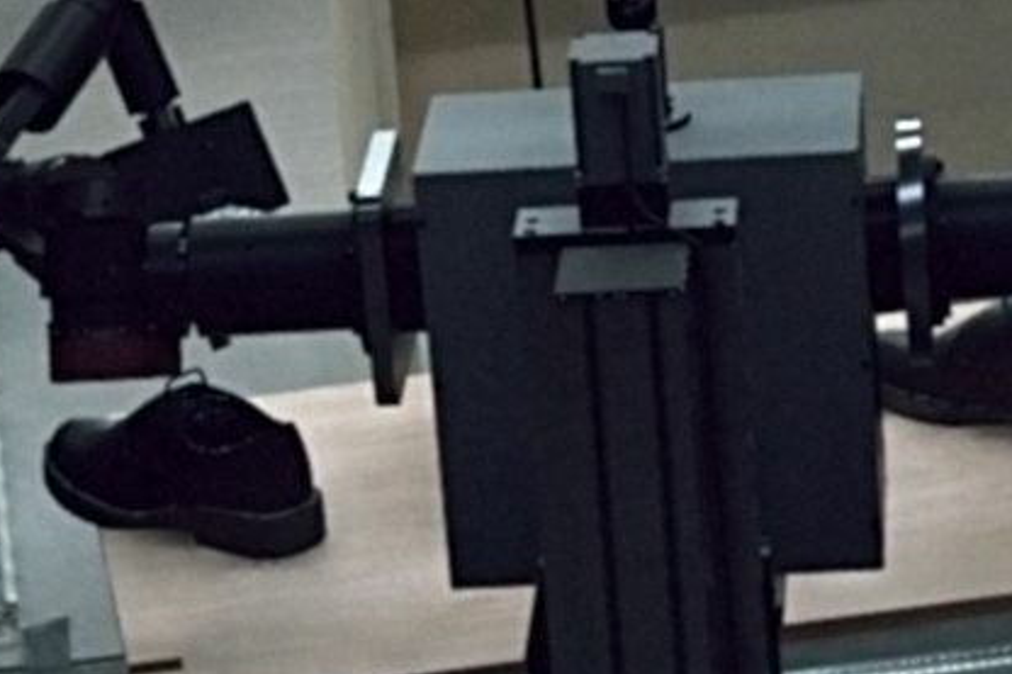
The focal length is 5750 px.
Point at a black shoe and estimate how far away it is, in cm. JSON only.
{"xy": [188, 429], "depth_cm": 442.5}
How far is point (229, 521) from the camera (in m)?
4.371
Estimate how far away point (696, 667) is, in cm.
364.5
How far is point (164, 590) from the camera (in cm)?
433.2
